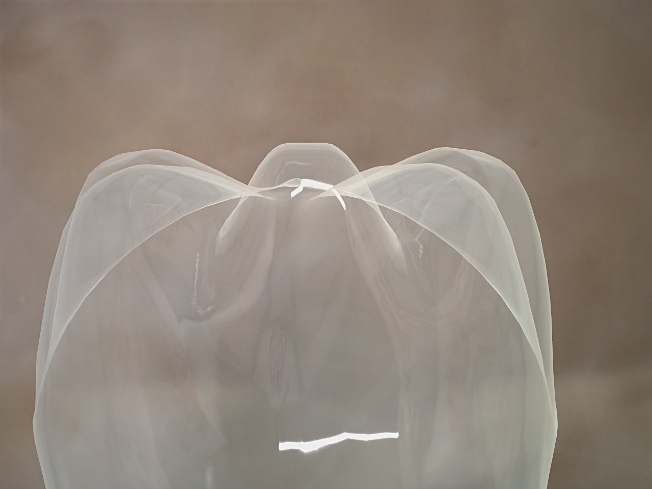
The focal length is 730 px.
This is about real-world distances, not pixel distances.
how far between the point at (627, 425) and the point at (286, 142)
Estimated: 3 in.
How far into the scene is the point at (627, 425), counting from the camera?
It's about 5 in away.
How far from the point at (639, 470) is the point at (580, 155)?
~2 in
